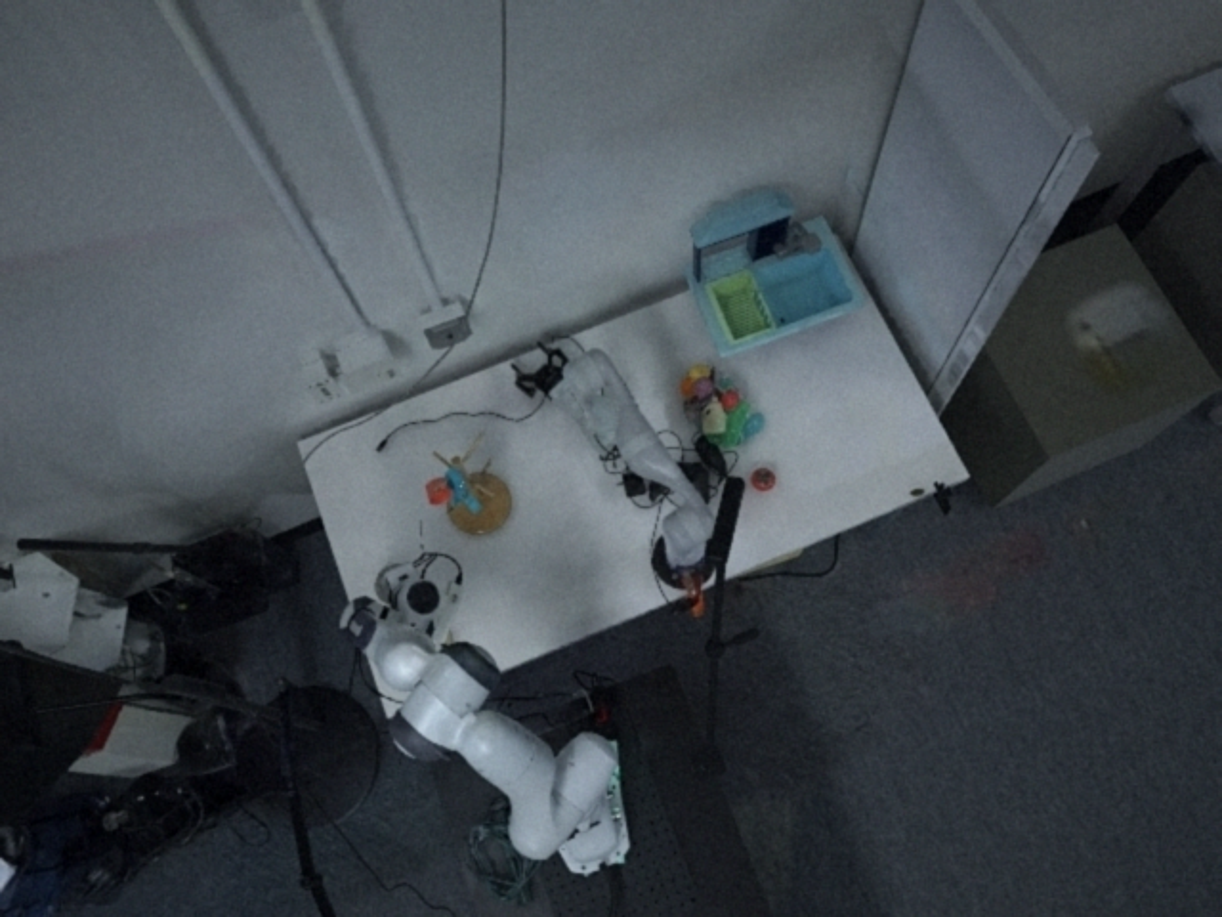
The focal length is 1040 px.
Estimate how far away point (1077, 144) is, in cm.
173.0
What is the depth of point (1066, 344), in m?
2.956
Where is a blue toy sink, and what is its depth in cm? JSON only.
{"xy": [818, 293], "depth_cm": 279.0}
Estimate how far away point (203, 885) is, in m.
3.075
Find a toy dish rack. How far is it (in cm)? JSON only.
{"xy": [736, 283], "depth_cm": 272.4}
